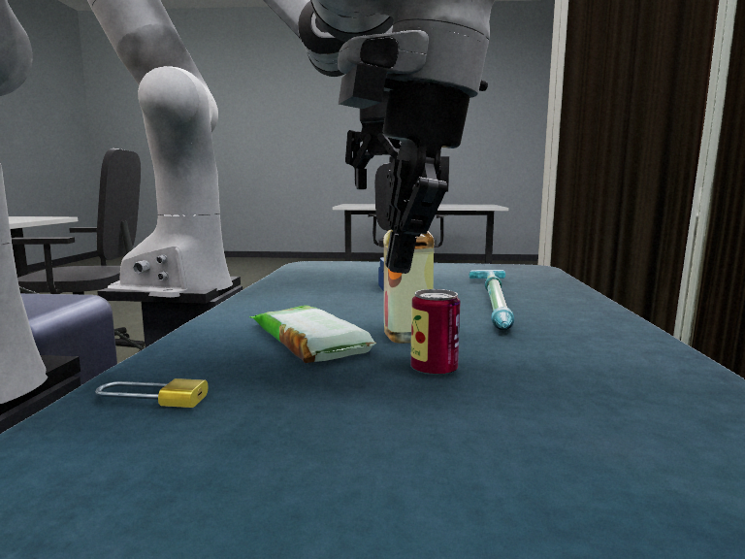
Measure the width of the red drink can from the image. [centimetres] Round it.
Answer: 5 centimetres.
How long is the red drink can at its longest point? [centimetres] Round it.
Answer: 10 centimetres.
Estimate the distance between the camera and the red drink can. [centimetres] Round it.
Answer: 53 centimetres.
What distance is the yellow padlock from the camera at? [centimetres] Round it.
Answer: 46 centimetres.
